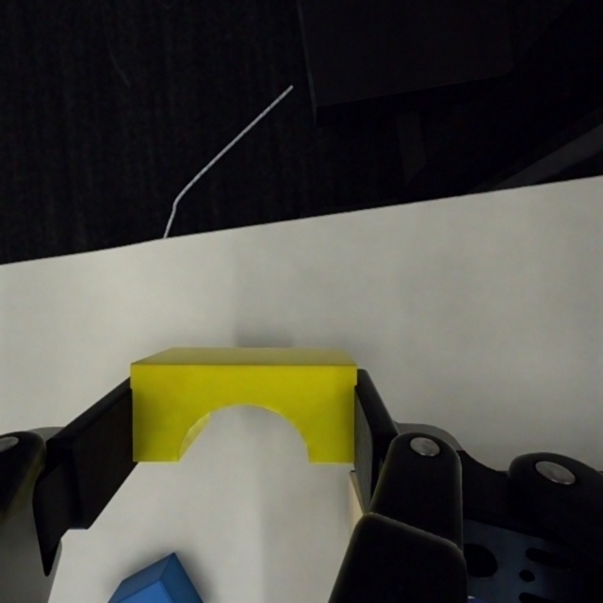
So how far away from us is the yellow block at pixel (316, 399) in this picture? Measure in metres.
0.085 m
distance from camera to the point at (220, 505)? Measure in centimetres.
14.5 cm
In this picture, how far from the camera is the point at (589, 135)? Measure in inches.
8.1 in
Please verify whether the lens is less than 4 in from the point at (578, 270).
no
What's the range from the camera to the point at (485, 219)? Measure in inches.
5.5 in
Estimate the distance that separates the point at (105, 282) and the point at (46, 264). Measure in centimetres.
2.8 cm
